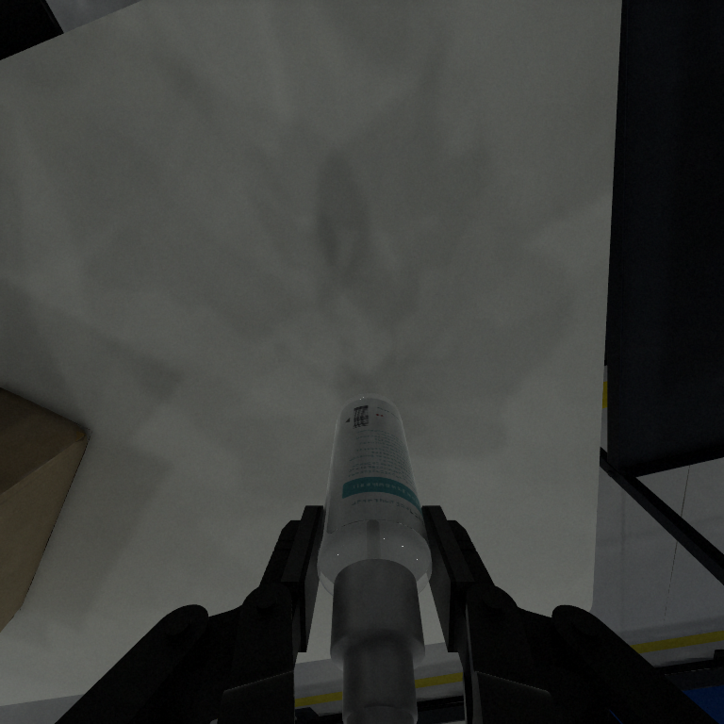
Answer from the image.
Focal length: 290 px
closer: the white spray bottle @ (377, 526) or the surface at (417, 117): The white spray bottle @ (377, 526).
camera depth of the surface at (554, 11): 0.140 m.
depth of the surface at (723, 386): 0.466 m.
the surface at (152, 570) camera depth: 0.303 m.
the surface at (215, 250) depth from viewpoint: 0.182 m.
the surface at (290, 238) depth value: 0.179 m.
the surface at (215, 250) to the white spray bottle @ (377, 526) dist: 0.180 m.
